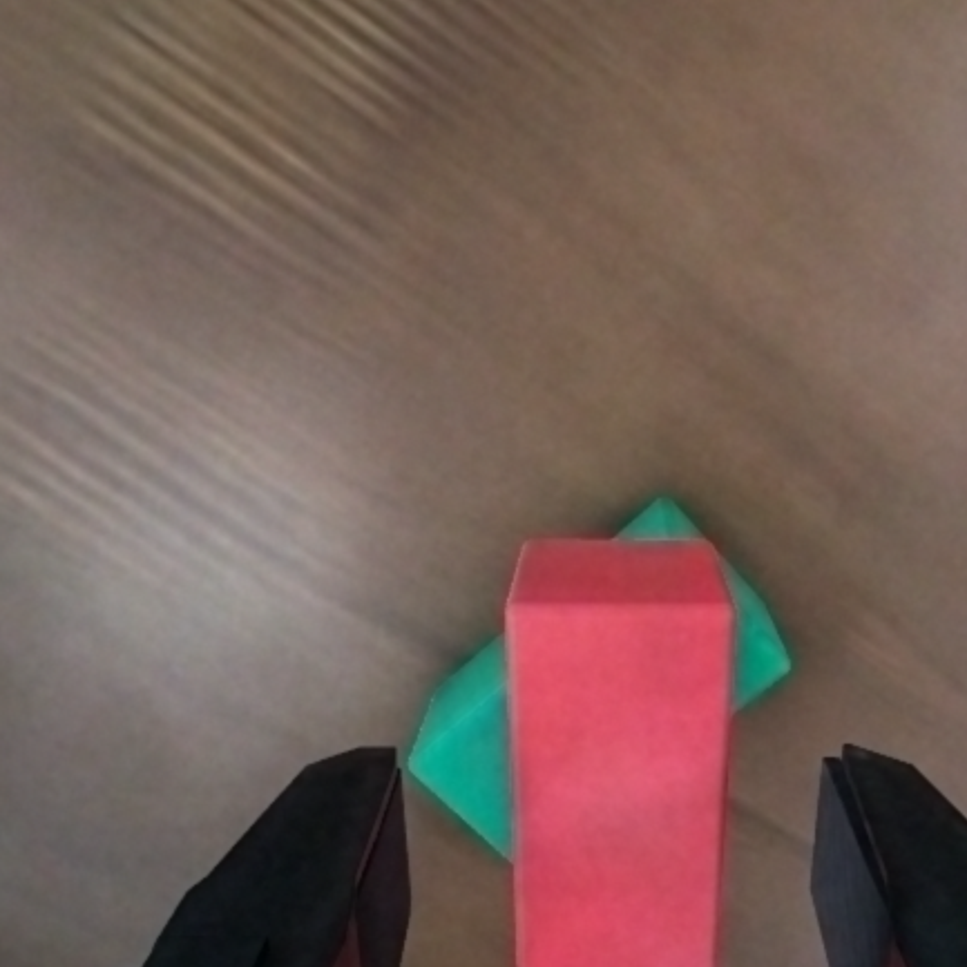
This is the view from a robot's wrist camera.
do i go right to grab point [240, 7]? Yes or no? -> No.
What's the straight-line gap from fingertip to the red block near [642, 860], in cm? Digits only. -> 1.1
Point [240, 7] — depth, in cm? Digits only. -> 14.6
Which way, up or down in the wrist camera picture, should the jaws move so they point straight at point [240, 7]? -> up
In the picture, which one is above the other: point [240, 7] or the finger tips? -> Point [240, 7].
